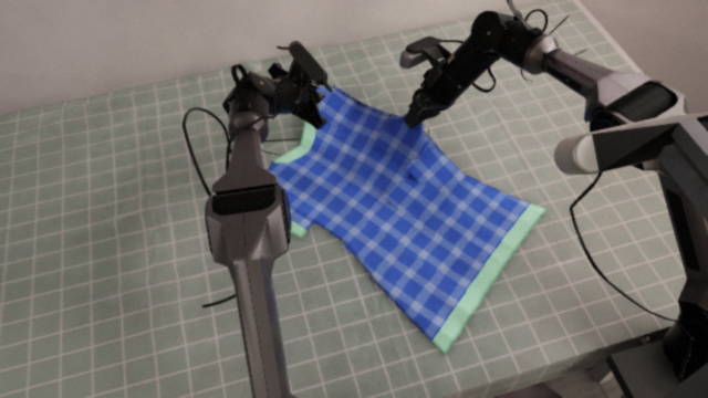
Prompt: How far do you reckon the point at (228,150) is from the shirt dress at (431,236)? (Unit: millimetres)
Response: 393mm

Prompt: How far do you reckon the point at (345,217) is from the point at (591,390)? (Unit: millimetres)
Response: 991mm

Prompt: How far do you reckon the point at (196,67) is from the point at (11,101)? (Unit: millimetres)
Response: 375mm

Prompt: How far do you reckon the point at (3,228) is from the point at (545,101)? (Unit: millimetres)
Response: 1057mm

